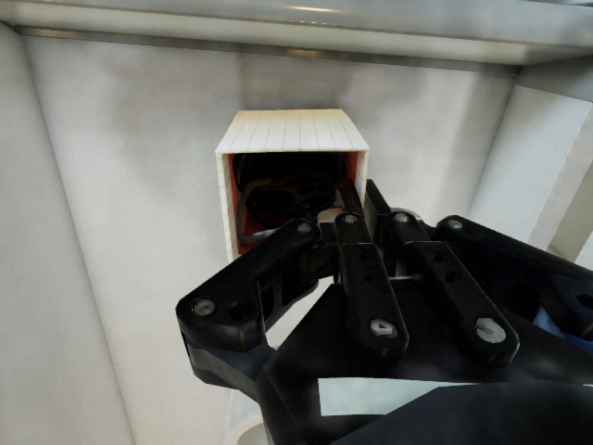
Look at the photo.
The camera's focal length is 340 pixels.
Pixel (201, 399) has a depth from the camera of 15 in.
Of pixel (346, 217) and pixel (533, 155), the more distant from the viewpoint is pixel (533, 155).
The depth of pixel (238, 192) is 7 in.
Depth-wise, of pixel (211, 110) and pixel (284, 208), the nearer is pixel (284, 208).
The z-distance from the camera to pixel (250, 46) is 8 in.
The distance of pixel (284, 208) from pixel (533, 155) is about 6 in.
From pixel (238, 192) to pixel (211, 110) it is 3 in.
